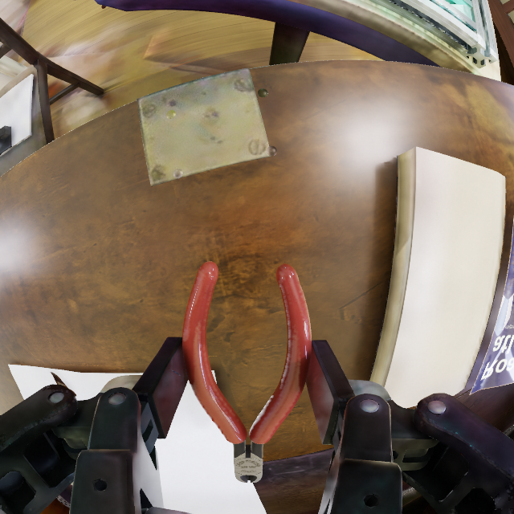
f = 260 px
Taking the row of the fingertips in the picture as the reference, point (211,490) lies below it.
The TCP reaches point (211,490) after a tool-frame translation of 1.9 inches to the left, 9.6 inches down and 2.6 inches forward.
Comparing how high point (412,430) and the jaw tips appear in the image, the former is lower.
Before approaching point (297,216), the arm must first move 1.2 inches to the right and 2.2 inches up.
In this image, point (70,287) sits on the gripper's left.
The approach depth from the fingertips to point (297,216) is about 2.7 inches.
